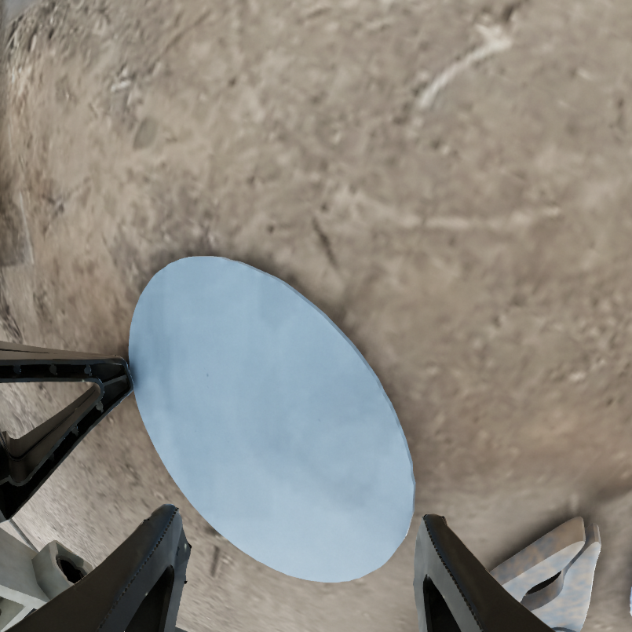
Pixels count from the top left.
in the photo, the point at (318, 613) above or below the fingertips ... below
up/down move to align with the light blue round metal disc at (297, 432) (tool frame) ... up: 1 centimeter
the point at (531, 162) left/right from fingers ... right: 5 centimeters
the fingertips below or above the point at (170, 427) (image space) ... below
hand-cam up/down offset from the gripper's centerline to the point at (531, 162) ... up: 8 centimeters
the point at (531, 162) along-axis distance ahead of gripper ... 3 centimeters
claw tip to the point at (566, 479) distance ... 8 centimeters
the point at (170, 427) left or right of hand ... left
